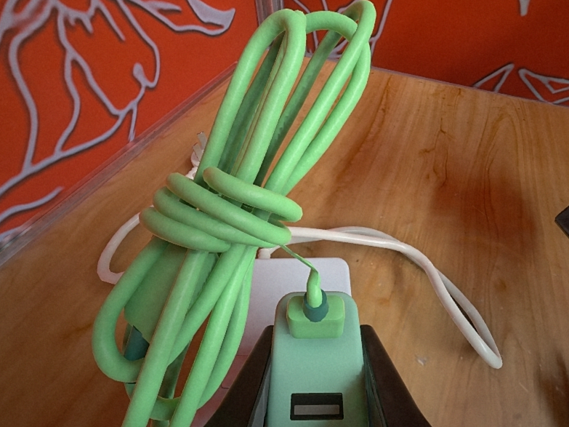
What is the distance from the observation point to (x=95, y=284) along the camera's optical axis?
0.229 metres

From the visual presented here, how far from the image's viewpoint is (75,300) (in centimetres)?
22.4

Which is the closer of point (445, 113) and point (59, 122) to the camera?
point (59, 122)

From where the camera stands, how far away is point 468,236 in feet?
0.709

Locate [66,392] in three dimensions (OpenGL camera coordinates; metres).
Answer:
(-0.119, -0.098, -0.190)

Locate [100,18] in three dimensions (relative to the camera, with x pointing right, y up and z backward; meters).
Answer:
(-0.162, 0.176, -0.273)

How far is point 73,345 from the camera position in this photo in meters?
0.206

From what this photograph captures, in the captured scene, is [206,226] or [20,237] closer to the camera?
[206,226]

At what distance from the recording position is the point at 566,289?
184 mm

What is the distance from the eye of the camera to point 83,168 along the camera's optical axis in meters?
0.313

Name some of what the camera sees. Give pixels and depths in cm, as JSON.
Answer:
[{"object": "white power cord", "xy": [343, 235], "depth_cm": 18.7}]

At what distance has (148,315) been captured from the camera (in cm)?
5.9

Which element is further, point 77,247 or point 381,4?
point 381,4

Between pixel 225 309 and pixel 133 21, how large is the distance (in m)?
0.346

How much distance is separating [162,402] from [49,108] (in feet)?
0.957

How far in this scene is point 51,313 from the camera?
22.0 centimetres

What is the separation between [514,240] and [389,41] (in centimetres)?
35.4

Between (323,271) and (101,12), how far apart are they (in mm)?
299
